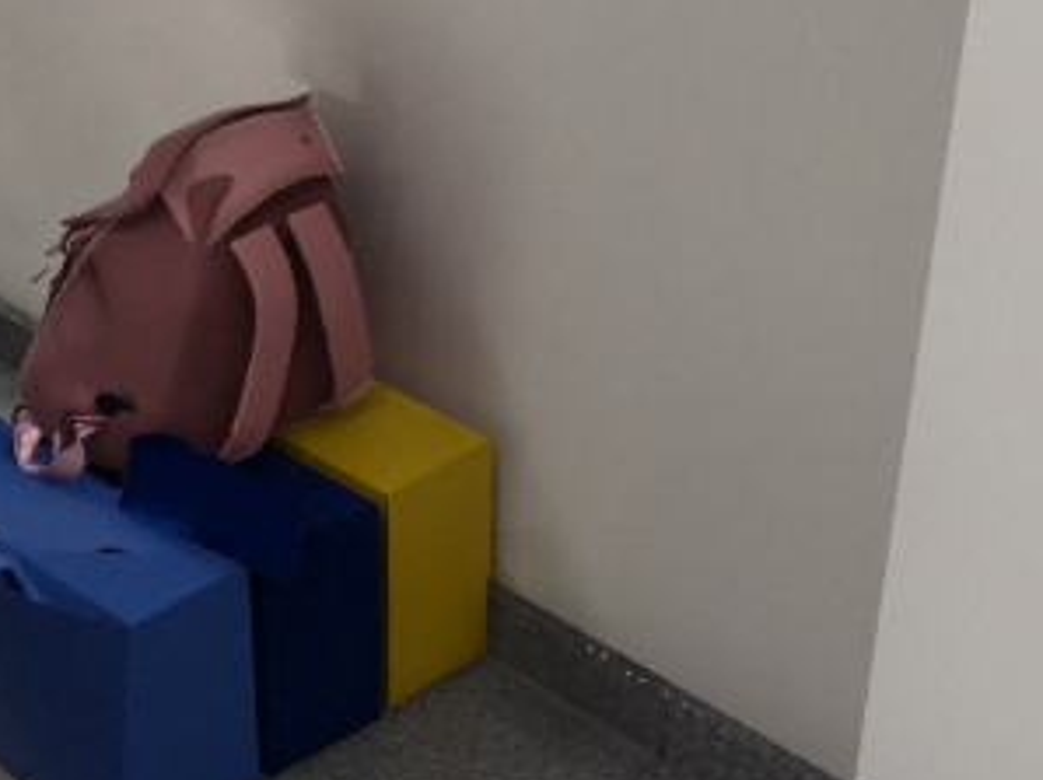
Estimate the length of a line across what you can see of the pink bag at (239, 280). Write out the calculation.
Actual size ≈ 29.5 cm
Endpoints: (46, 308), (352, 264)
Apparent size = √((352 - 46)² + (308 - 264)²) = 309 px
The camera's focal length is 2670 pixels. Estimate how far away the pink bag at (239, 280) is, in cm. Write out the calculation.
Depth = focal length × actual size / apparent size = 2670 × 29.5 / 309 = 254.9 cm
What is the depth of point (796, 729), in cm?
240.0
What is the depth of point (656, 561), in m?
2.46
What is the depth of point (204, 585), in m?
2.32
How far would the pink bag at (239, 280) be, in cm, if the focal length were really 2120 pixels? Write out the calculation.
Depth = focal length × actual size / apparent size = 2120 × 29.5 / 309 = 202.4 cm
